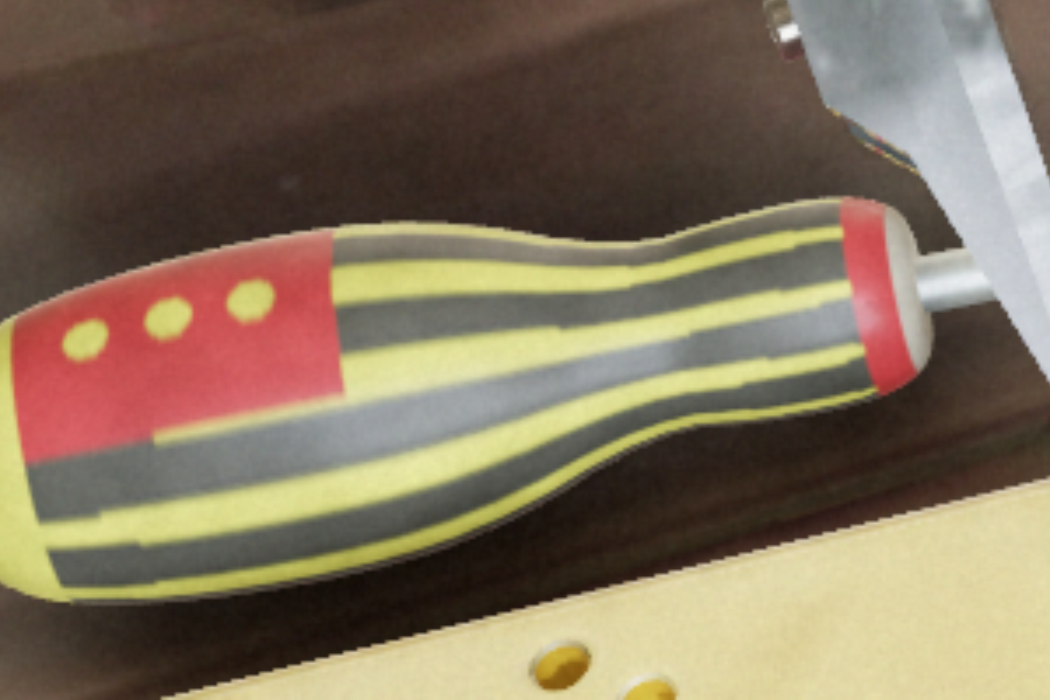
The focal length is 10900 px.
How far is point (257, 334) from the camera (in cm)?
111.1
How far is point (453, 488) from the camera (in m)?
1.11
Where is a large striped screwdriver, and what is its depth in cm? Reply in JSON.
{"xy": [239, 467], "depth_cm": 110.9}
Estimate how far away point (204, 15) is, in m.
1.19
